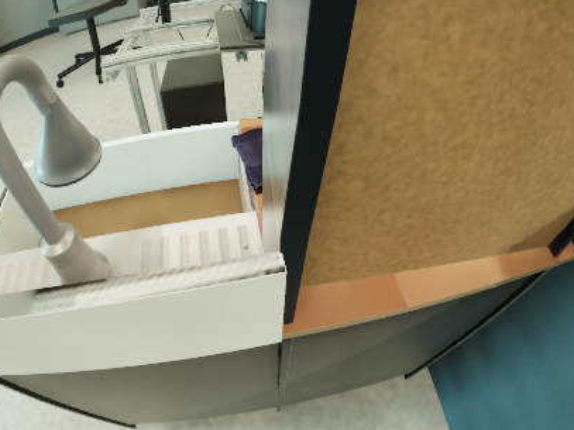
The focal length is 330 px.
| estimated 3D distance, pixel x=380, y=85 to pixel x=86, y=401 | 511 mm. |
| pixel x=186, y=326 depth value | 189 mm. |
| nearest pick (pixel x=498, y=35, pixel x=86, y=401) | Pixel x=498, y=35. |
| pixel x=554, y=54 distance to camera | 122 mm. |
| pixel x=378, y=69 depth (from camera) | 129 mm. |
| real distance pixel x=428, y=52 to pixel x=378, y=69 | 25 mm. |
